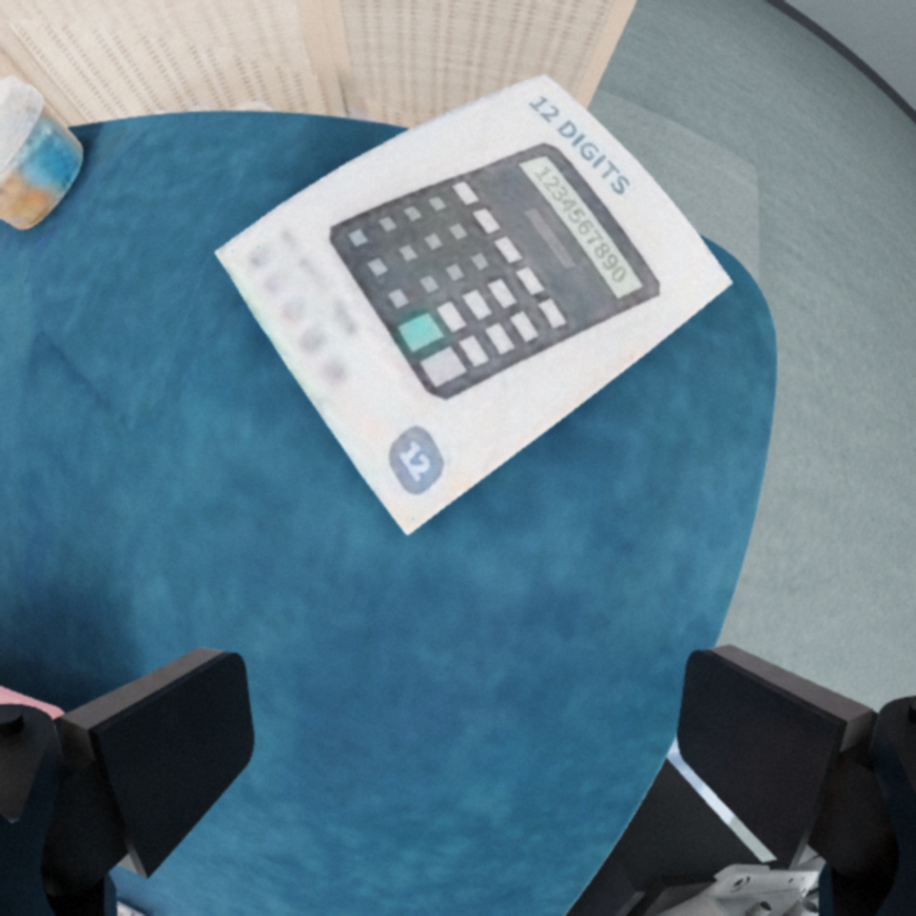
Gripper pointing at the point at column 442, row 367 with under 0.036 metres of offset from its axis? No.
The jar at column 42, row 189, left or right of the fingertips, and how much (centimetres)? Left: 23.3 centimetres.
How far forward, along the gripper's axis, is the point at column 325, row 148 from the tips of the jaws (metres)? 0.081 metres.
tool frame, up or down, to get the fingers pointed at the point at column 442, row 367 Up.
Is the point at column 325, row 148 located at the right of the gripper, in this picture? No.
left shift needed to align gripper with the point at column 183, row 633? Yes.
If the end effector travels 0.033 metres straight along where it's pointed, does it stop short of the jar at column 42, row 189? Yes.
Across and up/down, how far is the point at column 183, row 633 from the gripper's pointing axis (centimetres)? Left: 11.9 centimetres, down: 2.2 centimetres.
